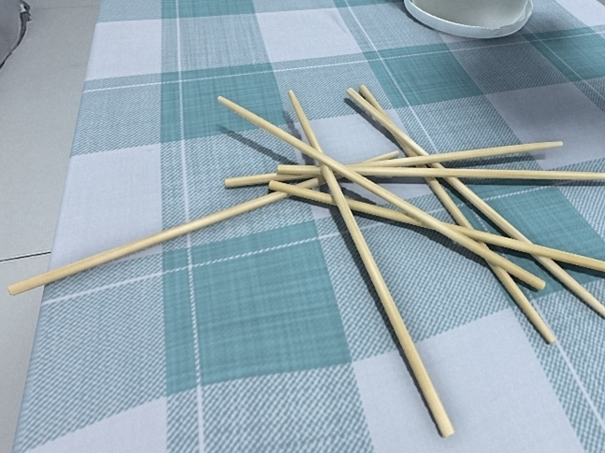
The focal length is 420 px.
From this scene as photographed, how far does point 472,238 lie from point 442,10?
0.744 feet

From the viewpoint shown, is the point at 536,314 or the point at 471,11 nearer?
the point at 536,314

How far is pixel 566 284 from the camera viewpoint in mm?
190

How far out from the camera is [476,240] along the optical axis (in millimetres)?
205

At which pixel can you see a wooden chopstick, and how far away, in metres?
(507, 281), 0.191 metres

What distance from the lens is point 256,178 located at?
23.4cm

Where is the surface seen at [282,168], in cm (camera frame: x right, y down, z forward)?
(-1.0, -3.2, 22.9)

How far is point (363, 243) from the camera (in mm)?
199

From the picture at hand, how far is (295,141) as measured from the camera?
226mm

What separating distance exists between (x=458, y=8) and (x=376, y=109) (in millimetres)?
143

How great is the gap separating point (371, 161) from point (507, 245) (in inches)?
3.53

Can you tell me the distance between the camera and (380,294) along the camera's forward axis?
187 mm

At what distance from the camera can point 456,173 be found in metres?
0.223

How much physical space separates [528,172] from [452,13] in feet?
0.588

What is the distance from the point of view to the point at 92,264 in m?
0.213

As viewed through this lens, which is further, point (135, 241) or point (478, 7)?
point (478, 7)

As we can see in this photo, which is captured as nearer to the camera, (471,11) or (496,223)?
(496,223)

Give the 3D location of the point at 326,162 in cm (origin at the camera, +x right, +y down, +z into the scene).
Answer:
(1.3, -3.4, 22.0)
